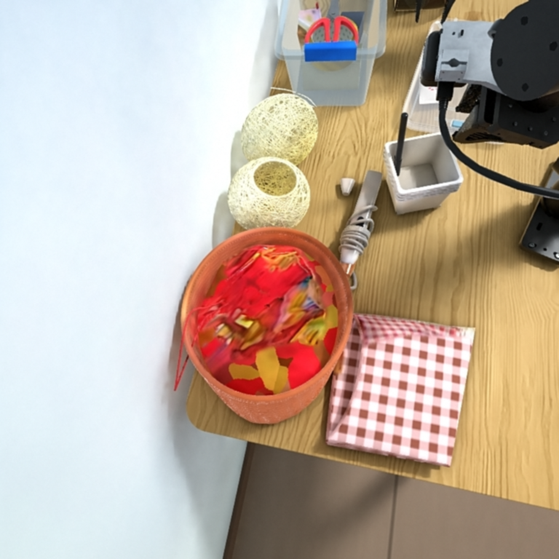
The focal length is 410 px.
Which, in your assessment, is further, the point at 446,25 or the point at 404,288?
the point at 404,288

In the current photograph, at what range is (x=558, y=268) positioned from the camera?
0.638 meters

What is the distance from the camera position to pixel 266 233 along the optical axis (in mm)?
618

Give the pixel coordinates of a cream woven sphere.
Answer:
[301,209]

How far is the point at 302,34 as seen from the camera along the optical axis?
79.9 centimetres

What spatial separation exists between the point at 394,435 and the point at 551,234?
1.309ft

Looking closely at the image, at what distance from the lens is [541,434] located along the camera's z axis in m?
0.559

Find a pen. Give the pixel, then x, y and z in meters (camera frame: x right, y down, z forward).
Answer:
(404, 117), at (0.176, -0.228, 0.577)

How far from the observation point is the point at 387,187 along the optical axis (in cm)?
72.6

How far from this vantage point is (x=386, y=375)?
563 millimetres

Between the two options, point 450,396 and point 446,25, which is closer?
point 446,25

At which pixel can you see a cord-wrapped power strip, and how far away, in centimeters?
(355, 231), 65.5 centimeters

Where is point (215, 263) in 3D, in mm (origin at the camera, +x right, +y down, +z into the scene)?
(-98, -25, 626)

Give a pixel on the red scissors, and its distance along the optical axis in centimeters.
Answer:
(345, 21), 72.0 centimeters

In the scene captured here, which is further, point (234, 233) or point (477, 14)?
point (477, 14)

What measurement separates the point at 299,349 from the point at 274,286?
0.098 metres

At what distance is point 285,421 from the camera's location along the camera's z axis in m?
0.604

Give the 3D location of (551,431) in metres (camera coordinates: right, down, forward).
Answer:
(0.370, 0.208, 0.559)

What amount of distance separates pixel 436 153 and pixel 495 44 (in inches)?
16.65

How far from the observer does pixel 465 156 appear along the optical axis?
1.126 feet

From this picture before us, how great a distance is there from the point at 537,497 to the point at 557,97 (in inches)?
19.21
